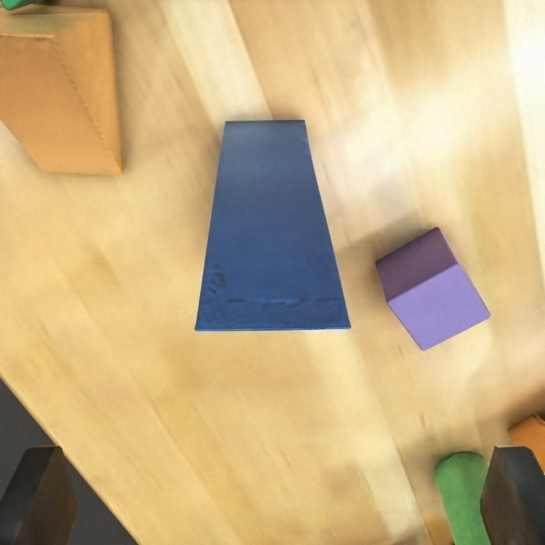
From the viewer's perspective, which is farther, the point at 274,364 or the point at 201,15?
the point at 274,364

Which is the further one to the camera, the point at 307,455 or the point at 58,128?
the point at 307,455

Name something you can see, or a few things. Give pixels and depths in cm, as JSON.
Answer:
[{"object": "tall blue triangle block", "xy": [262, 184], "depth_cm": 19.9}, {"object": "purple block", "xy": [425, 278], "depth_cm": 26.2}]

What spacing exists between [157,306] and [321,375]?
10.5 cm

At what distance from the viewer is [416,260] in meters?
0.276

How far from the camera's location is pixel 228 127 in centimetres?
25.0

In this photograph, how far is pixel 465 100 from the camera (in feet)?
0.836

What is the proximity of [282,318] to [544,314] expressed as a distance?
23.7cm

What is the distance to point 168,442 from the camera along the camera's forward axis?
0.367m

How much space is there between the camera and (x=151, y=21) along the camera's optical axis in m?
0.236

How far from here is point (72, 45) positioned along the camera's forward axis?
189mm

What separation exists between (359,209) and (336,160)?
1.12 inches

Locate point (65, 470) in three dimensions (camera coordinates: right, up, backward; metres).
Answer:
(-0.042, -0.040, -0.115)

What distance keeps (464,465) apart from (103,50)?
0.316m

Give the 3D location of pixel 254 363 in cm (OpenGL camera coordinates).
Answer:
(-1.1, -5.3, -33.3)

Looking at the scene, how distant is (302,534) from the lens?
0.420 m

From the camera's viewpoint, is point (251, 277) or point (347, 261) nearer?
point (251, 277)

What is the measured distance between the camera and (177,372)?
336 millimetres
